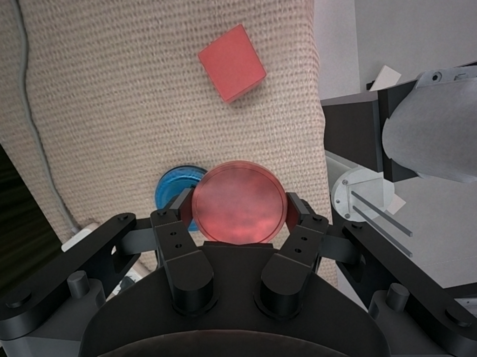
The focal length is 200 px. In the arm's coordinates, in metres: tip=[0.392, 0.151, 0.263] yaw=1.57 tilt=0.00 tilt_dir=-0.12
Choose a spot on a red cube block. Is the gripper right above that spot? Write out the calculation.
Red cube block: at (238, 62)
Where the gripper would land: (241, 149)
Offset right in the image ≈ -0.008 m
Offset up in the image ≈ 0.133 m
Image right, in the arm's axes = (cos(yaw), sin(yaw)) = (cos(1.57), sin(1.57)) = (0.001, 1.000)
Image up, in the arm's axes = (-sin(yaw), cos(yaw)) = (-1.000, 0.001)
Move = offset right · image right + offset up · image up = -0.008 · (0.001, 1.000) + 0.133 · (-1.000, 0.001) = (-0.133, -0.008) m
Target = tip + move = (0.392, 0.151) + (-0.133, -0.008) = (0.259, 0.143) m
Length of the move = √((-0.133)² + (-0.008)²) = 0.133 m
Lined up (within 0.02 m)? 0.133 ≥ 0.02, so no
